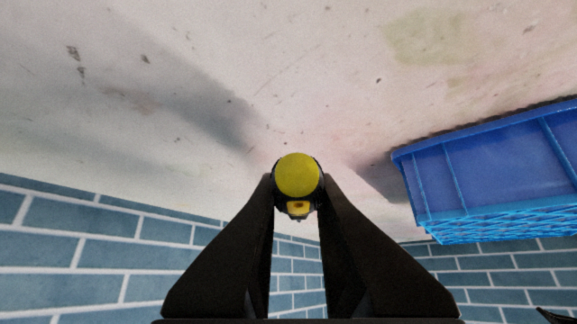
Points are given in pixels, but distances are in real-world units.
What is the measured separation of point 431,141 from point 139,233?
0.39 m

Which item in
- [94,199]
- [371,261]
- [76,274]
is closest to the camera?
[371,261]

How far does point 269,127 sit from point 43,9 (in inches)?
4.71

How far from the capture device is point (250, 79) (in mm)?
131

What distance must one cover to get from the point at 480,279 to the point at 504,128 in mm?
696

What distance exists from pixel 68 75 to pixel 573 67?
0.880 feet

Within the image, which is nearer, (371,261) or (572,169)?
(371,261)

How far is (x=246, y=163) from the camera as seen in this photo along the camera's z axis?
22.5 cm

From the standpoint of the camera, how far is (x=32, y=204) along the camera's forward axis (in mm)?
273

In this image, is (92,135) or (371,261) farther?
(92,135)

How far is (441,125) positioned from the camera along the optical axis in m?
0.17

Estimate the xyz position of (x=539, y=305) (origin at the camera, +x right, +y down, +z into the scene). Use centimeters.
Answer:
(60.1, 34.4, 57.1)

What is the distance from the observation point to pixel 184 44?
0.11 metres

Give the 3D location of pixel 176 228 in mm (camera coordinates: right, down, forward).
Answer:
(-190, 112, 404)

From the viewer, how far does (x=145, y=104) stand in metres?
0.15

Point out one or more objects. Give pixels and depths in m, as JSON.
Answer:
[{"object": "blue bin", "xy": [492, 193], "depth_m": 0.160}]

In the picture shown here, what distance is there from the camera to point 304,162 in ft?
0.31

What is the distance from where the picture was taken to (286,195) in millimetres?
94
